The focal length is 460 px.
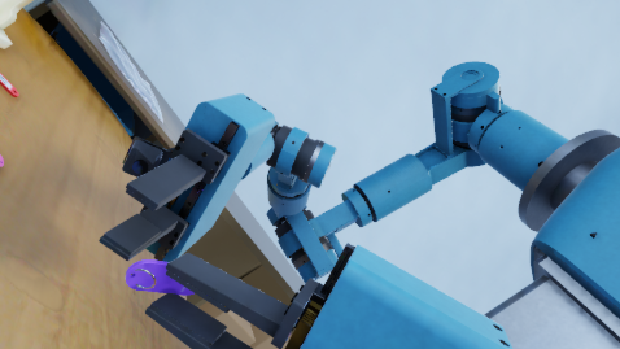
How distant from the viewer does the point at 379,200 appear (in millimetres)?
826

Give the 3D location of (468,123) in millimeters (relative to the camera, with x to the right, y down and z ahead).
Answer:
(275, -87, 808)

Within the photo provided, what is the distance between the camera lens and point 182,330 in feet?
0.81

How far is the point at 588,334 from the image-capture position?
51.2cm

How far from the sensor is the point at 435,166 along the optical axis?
85.4 cm

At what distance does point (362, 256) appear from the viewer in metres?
0.23

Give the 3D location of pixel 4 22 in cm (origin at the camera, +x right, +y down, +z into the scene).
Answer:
(-40.5, -20.1, 58.5)

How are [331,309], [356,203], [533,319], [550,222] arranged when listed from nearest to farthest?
1. [331,309]
2. [533,319]
3. [550,222]
4. [356,203]

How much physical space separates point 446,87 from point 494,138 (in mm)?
117

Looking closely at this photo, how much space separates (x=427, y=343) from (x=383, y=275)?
3.5 centimetres

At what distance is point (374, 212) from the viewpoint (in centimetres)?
84.7

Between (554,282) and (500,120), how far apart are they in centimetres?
29.6

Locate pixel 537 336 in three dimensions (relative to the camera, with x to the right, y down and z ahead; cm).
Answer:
(25.5, 18.3, 52.8)

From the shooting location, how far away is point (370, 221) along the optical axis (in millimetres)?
844

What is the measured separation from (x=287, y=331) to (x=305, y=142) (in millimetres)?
354

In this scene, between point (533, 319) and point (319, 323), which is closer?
point (319, 323)

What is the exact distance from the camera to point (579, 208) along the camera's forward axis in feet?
1.88

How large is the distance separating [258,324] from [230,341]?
0.112ft

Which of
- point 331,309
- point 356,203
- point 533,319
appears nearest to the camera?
point 331,309

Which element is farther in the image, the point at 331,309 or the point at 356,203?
the point at 356,203

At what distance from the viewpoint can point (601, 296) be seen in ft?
1.67

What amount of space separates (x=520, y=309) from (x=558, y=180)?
0.21 metres
